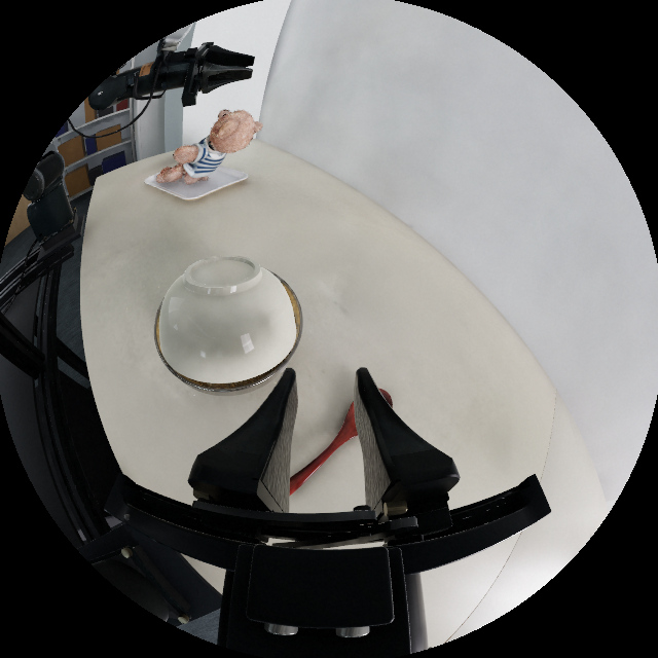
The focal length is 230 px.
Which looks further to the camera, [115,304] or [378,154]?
[378,154]

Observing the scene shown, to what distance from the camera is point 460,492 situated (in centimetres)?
20.8

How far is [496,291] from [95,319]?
2.491 feet

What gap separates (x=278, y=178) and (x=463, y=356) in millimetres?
597

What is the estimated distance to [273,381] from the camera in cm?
23.7

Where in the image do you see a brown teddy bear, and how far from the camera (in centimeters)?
(224, 134), 30.0 centimeters

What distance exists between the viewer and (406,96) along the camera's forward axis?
33.7cm

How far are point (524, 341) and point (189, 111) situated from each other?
130.2 cm

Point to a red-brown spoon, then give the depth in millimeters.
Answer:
(348, 429), 218 millimeters

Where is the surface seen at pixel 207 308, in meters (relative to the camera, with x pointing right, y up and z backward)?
(-0.075, 0.012, -0.129)

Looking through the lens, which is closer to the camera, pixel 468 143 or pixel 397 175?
pixel 468 143

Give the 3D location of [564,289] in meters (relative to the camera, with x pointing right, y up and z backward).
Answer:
(0.511, 0.086, -0.307)

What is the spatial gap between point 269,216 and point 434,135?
430 millimetres

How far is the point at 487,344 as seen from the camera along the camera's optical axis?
37.0 cm

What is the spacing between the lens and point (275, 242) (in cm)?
35.9

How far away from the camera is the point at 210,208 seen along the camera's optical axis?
0.38 m

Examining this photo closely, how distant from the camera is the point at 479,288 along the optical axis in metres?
0.47

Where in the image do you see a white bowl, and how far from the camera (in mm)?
(222,305), 132 mm

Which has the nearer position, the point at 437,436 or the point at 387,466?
the point at 387,466

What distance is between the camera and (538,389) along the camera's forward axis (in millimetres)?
354
